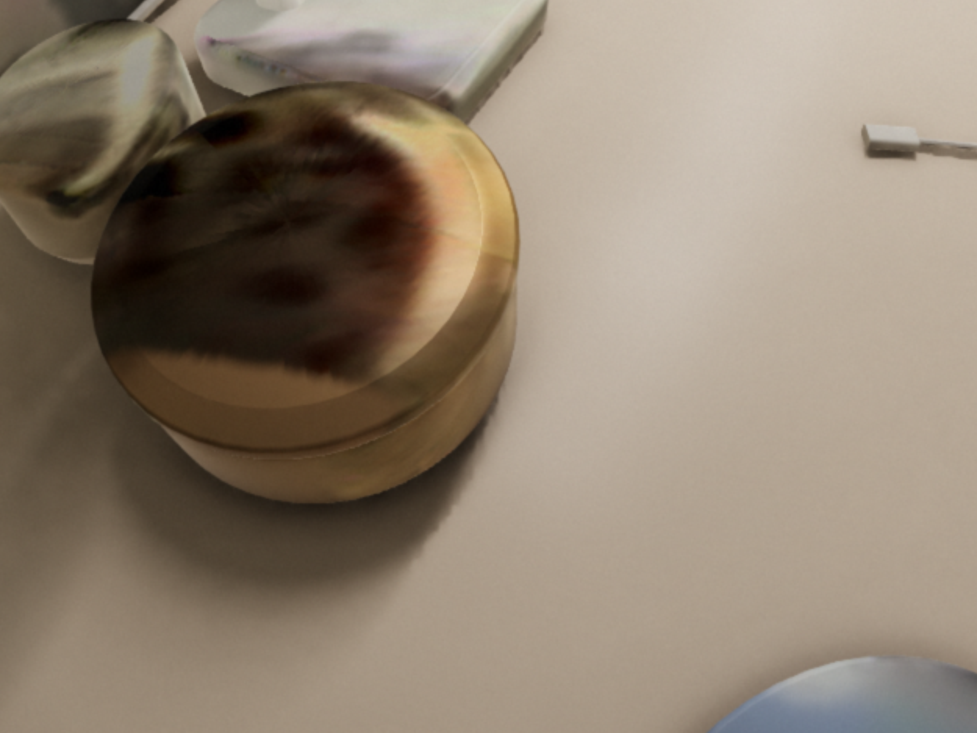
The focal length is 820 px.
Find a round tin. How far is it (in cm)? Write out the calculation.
Position in the image: (336, 249)
Edge pixels: (109, 368), (503, 171)
Size in the image = sqrt((503 - 109)^2 + (368 - 171)^2) = 441 px
Actual size ≈ 12.0 cm
Depth = focal length * actual size / size in the image = 820 * 12.0 / 441 = 22.3 cm
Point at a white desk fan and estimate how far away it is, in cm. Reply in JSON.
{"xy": [452, 50], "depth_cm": 29.3}
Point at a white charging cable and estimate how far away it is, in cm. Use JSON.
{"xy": [880, 133], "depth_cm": 28.8}
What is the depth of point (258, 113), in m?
0.242
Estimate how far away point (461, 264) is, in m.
0.210
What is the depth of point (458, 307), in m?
0.204
